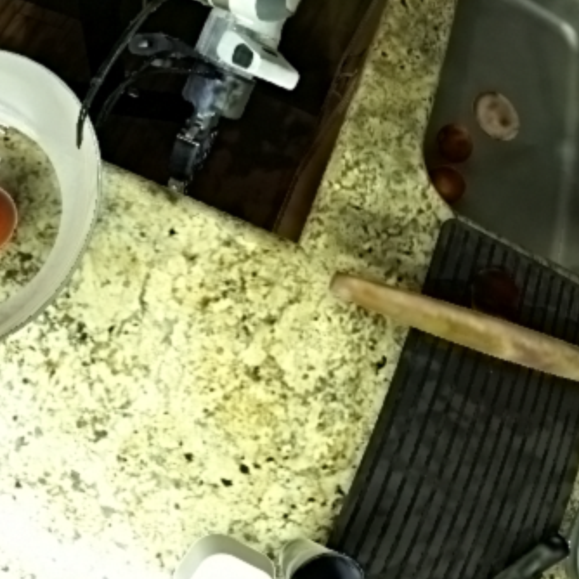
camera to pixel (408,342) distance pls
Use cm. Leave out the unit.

56.0

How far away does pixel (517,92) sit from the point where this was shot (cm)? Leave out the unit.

98.9

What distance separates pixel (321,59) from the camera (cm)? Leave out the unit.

167.7

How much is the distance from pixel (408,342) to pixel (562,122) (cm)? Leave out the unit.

74.4

